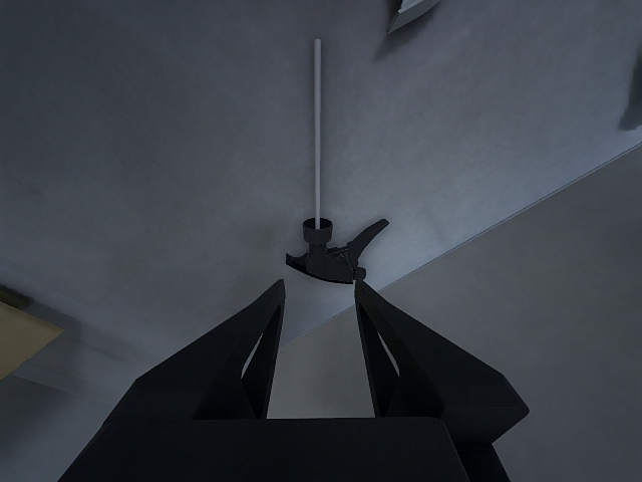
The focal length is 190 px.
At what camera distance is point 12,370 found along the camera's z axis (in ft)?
0.66

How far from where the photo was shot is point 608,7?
119mm

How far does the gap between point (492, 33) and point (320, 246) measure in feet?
0.62

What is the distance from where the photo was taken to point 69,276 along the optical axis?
22.2 cm

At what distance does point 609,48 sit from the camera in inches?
5.06

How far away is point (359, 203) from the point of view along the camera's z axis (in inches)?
7.12

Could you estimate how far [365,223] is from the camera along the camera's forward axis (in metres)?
0.19

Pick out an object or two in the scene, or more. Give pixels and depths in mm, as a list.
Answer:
- black trigger sprayer (329,259): 188 mm

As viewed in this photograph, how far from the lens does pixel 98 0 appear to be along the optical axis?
0.12m

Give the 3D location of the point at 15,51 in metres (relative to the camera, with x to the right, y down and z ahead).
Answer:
(-0.206, -0.127, 0.126)

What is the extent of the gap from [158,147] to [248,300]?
18.4 cm

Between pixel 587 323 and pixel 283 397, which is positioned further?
pixel 283 397

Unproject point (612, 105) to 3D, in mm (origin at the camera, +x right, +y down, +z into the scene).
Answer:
(225, -104, 145)

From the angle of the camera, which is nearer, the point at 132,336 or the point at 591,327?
the point at 591,327

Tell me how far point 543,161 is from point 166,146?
12.71 inches

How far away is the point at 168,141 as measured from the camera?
0.503 ft

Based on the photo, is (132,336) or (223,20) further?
(132,336)

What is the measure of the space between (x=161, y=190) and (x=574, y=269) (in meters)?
0.34
